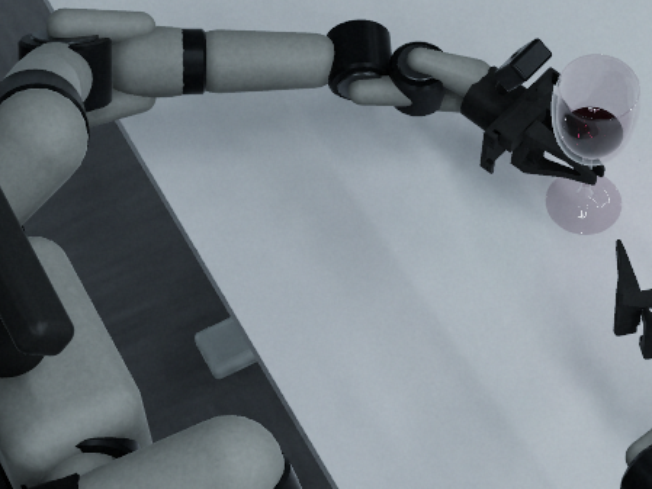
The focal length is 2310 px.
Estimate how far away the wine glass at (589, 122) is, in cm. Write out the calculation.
Physical size ≈ 10.2 cm
Opposite edges: (577, 162), (612, 56)
Apparent size = √((612 − 577)² + (162 − 56)²) = 112 px
Distance from the camera = focal length × physical size / apparent size = 2310 × 10.2 / 112 = 210.4 cm
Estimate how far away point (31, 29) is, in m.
3.44
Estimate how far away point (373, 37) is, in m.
2.21
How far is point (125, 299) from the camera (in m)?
3.15
